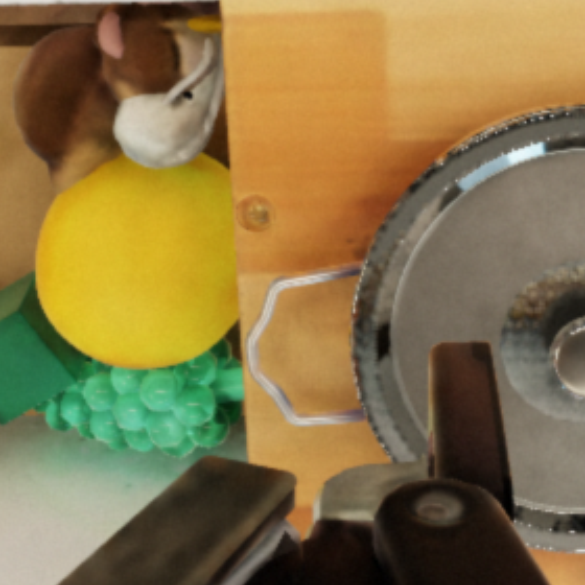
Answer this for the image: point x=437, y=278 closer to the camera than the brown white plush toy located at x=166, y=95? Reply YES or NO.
YES
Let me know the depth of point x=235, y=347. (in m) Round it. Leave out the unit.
0.43
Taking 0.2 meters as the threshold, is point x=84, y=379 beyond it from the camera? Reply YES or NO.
YES
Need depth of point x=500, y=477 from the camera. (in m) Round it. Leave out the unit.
0.13
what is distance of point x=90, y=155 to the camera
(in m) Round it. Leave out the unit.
0.36
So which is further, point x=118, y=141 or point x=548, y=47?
point x=118, y=141
